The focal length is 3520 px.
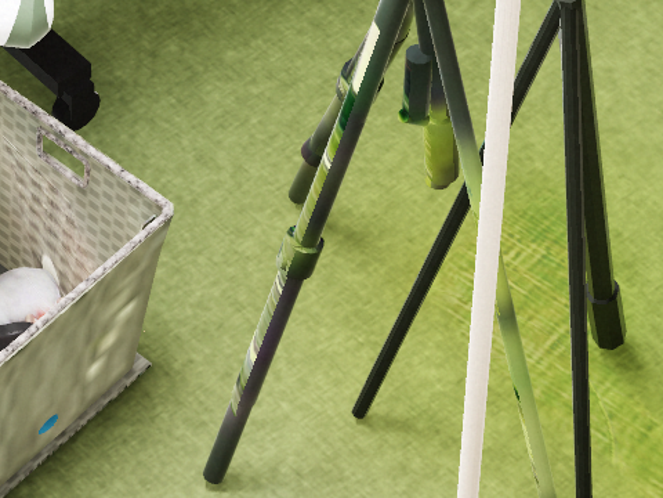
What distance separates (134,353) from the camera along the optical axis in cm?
473.3

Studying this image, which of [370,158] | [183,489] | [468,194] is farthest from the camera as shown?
[370,158]

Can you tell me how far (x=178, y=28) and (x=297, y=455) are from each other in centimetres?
79.8

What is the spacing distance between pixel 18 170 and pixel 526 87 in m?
0.851

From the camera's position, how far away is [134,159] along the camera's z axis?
16.438ft

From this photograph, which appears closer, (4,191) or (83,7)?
(4,191)

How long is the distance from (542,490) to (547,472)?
32 mm

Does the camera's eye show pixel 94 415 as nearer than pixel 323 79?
Yes

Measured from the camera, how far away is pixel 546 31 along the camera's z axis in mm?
4101

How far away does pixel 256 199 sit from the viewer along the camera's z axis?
4.968 meters

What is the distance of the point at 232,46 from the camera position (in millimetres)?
5158

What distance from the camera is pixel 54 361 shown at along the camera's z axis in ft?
14.817

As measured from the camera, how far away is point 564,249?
16.160 feet

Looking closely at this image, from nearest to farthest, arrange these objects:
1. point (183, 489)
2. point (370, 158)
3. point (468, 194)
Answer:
point (468, 194)
point (183, 489)
point (370, 158)

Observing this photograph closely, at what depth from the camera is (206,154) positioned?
5.021 metres

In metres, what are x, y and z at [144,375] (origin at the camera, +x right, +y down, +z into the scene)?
(-0.253, 0.171, 4.761)

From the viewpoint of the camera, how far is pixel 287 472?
466.3cm

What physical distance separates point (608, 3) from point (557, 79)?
176mm

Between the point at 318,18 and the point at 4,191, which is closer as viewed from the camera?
the point at 4,191

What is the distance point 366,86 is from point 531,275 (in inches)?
31.80

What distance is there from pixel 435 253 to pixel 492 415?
0.382 meters

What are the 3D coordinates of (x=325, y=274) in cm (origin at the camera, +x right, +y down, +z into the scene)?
(-0.9, 3.5, 488.4)

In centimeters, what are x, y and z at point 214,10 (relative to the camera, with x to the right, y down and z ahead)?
(-17.2, -35.2, 520.4)
